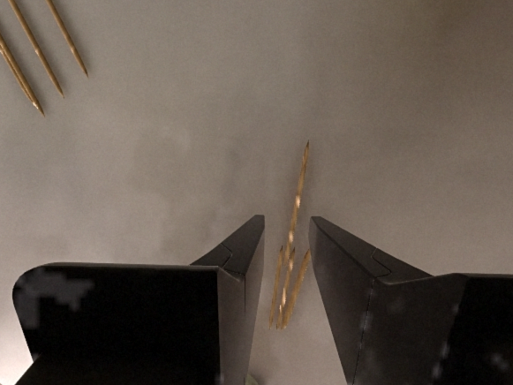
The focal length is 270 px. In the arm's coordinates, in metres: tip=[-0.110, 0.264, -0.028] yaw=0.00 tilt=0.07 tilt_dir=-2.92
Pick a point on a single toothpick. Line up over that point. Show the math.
Single toothpick: at (19, 15)
Where the gripper would land: (285, 198)
Gap right in the picture ≈ -0.122 m
Gap up in the picture ≈ 0.081 m
Picture right, in the arm's axes = (cos(yaw), sin(yaw)) = (cos(0.00), sin(0.00)) = (1.000, 0.000)
Picture up, in the arm's axes = (-sin(yaw), cos(yaw)) = (0.000, 1.000)
Move = gap right × picture right + gap up × picture up = -0.122 × (1.000, 0.000) + 0.081 × (0.000, 1.000) = (-0.122, 0.081) m
Goal = tip + move = (-0.110, 0.264) + (-0.122, 0.081) = (-0.232, 0.345) m
Distance to move = √((-0.122)² + 0.081²) = 0.146 m
Already lined up (within 0.02 m)? 0.146 ≥ 0.02, so no
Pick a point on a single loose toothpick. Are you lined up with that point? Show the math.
Single loose toothpick: at (64, 32)
Where the gripper would land: (285, 198)
Gap right in the picture ≈ -0.103 m
Gap up in the picture ≈ 0.075 m
Picture right, in the arm's axes = (cos(yaw), sin(yaw)) = (cos(0.00), sin(0.00)) = (1.000, 0.000)
Picture up, in the arm's axes = (-sin(yaw), cos(yaw)) = (0.000, 1.000)
Move = gap right × picture right + gap up × picture up = -0.103 × (1.000, 0.000) + 0.075 × (0.000, 1.000) = (-0.103, 0.075) m
Goal = tip + move = (-0.110, 0.264) + (-0.103, 0.075) = (-0.213, 0.339) m
Distance to move = √((-0.103)² + 0.075²) = 0.127 m
Lined up (within 0.02 m)? 0.127 ≥ 0.02, so no
